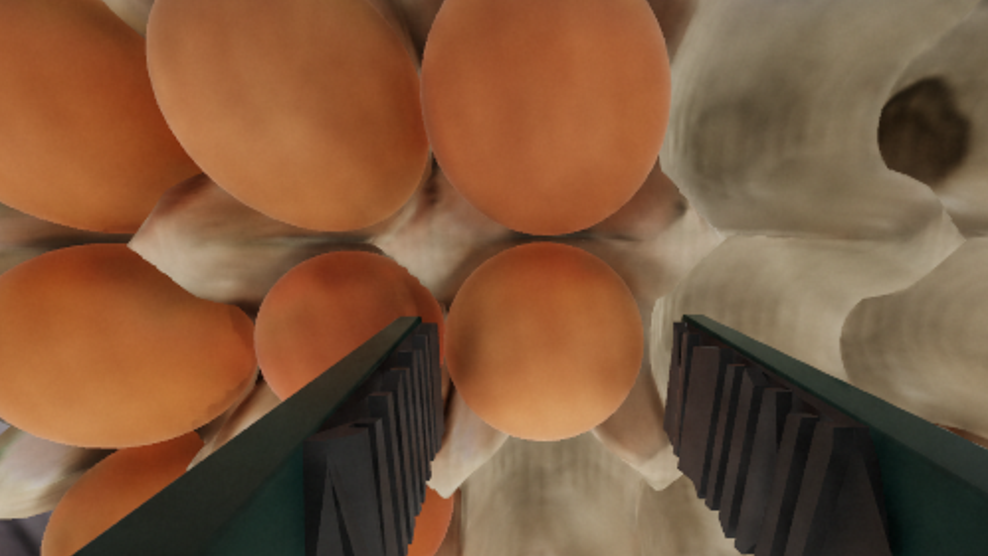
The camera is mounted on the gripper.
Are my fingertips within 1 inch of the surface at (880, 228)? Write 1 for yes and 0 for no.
0
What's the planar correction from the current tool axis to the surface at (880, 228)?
2.6 inches right, then 1.1 inches up
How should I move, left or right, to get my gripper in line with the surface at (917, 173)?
Right
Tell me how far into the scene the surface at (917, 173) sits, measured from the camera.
4.4 inches
